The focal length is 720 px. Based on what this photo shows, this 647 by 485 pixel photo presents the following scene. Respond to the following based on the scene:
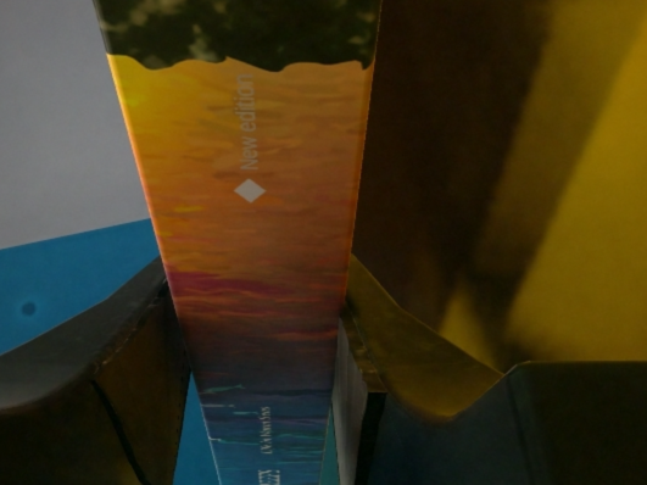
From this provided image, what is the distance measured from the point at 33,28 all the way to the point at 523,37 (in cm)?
49.8

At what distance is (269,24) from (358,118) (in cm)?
1.5

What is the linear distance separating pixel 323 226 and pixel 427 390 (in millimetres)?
25

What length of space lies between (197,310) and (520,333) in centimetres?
5.2

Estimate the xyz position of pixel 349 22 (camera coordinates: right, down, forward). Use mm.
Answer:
(2, -20, 65)

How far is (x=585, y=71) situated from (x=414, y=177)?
2.84 inches

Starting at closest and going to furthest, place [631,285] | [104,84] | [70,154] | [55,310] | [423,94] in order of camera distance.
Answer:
[631,285]
[423,94]
[55,310]
[104,84]
[70,154]

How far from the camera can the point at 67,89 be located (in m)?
0.570

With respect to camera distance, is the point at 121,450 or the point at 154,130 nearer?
the point at 154,130

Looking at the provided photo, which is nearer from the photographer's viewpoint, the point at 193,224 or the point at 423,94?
the point at 193,224

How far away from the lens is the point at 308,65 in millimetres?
69

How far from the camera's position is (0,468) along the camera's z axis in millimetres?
59

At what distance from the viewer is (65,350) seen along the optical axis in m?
0.089

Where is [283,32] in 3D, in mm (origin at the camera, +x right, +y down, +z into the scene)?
(-4, -19, 65)

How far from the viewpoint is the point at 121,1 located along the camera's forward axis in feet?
0.206

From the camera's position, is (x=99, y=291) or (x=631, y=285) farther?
(x=99, y=291)

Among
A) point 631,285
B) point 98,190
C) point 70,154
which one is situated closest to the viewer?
point 631,285

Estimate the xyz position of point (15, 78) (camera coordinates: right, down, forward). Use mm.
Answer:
(-237, -126, 548)

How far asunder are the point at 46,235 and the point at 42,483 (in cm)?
69.4

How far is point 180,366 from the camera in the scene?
0.440 ft

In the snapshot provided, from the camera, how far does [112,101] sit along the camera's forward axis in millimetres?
594

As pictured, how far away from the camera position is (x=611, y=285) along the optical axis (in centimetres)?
8.8

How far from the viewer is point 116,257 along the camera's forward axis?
0.330 metres
